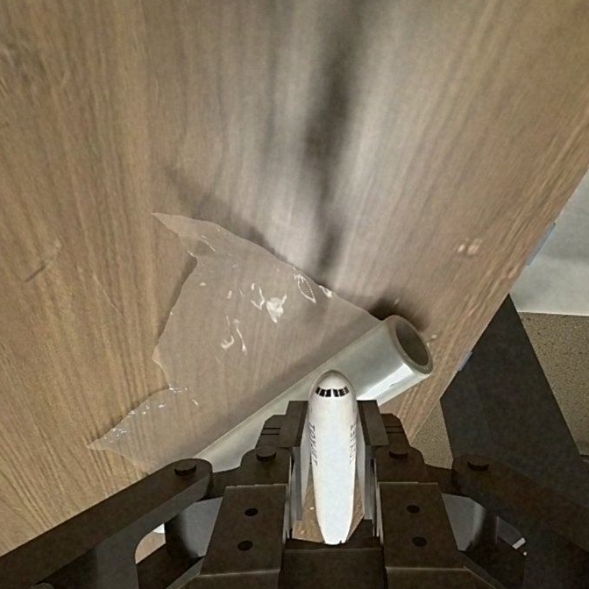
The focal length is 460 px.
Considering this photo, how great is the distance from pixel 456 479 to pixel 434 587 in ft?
0.154

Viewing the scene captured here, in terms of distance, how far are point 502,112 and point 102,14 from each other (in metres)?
0.167

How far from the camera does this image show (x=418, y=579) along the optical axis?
5.9cm

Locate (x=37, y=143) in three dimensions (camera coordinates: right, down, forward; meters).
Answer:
(-0.113, -0.067, 0.228)

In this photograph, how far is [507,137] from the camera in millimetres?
211

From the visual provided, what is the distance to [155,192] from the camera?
0.241 m

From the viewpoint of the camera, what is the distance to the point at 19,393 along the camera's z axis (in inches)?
13.98

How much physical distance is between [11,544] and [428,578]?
65.4 centimetres

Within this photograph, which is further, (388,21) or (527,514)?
(388,21)

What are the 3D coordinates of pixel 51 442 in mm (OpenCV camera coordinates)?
(-199, 125, 400)

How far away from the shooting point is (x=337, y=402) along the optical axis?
0.136 meters

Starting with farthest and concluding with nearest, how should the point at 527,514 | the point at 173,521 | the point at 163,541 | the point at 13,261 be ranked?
the point at 163,541
the point at 13,261
the point at 173,521
the point at 527,514

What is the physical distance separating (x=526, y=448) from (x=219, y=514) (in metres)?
0.682

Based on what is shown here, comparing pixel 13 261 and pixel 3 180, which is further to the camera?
pixel 13 261

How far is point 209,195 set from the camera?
9.44 inches

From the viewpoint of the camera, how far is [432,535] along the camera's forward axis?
0.235ft

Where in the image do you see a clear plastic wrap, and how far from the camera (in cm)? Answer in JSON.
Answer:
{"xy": [244, 294], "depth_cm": 27.9}

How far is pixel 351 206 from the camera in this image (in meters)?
0.239
